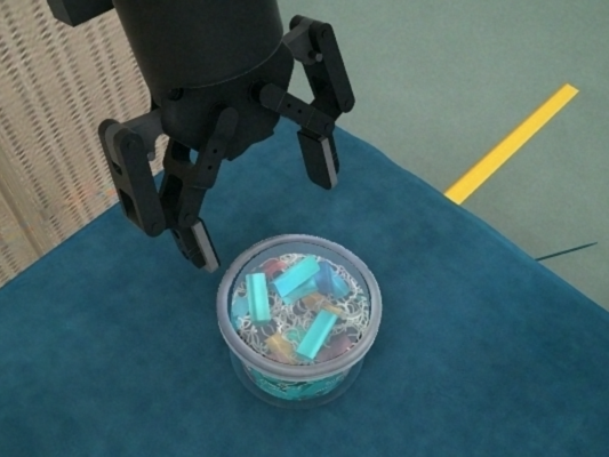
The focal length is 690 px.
Estimate depth: the spot at pixel [327, 42]. I need it in centimeters. Just the number.
38.2
Estimate depth: the spot at pixel [209, 11]. I need it in centimeters. Just the number.
30.2
Estimate depth: the spot at pixel [139, 0]. I need it in centimeters. Just the number.
30.1
Estimate depth: the spot at pixel [170, 152]. I need it in centimeters. Just the number.
37.4
Estimate depth: the spot at pixel [152, 153]. I need it in centimeters. Just the number.
33.9
